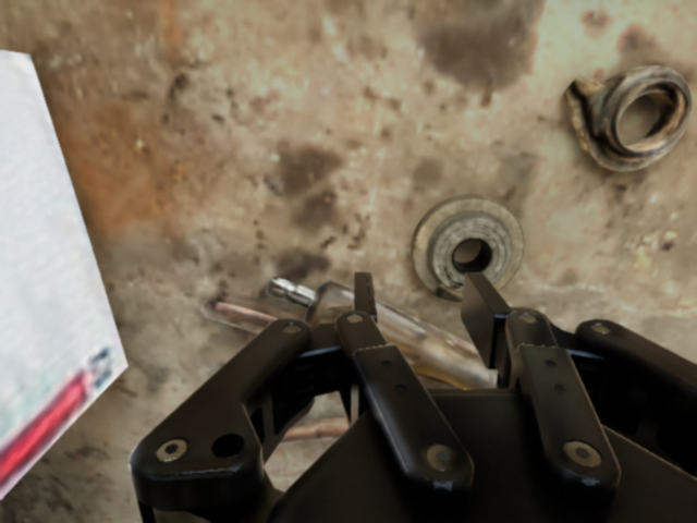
[request] Are the camera and the brown metal ring located at (608, 99) separated by more than 40 centimetres?
A) Yes B) No
[reply] B
[request] distance camera the round metal flange located at (469, 210)
A) 21 centimetres B) 11 centimetres C) 39 centimetres
[reply] A
[request] depth of pixel (50, 373)
A) 40 centimetres B) 19 centimetres
[reply] B
[request] Compare pixel (328, 470) with pixel (384, 332): which one is closer to the camera?
A) pixel (328, 470) B) pixel (384, 332)
[reply] A
[request] What's the distance to pixel (81, 387) from the camera position?
A) 10 centimetres B) 4 centimetres C) 21 centimetres
[reply] C
